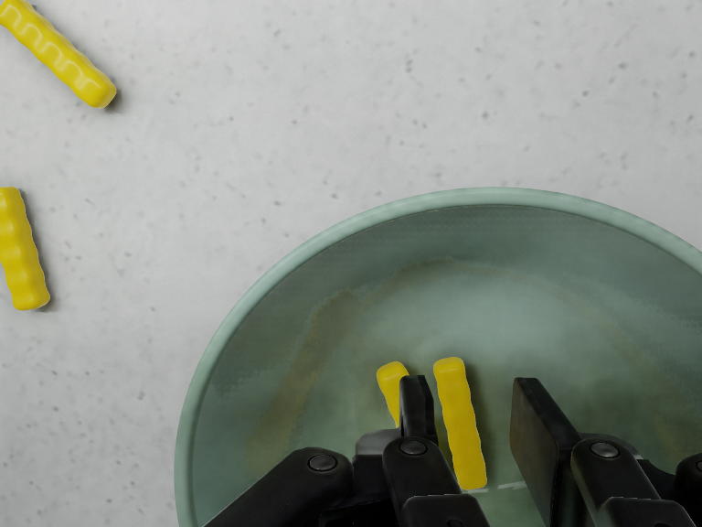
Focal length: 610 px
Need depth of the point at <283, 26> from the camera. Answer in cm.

about 22.6 cm

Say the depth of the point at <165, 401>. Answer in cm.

about 26.1 cm

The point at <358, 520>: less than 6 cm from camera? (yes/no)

no

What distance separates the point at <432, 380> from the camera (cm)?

about 23.9 cm

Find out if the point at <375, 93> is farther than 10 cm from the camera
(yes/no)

yes

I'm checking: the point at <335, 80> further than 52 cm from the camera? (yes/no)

no

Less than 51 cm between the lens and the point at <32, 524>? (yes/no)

yes

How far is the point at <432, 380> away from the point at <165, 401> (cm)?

about 11.4 cm

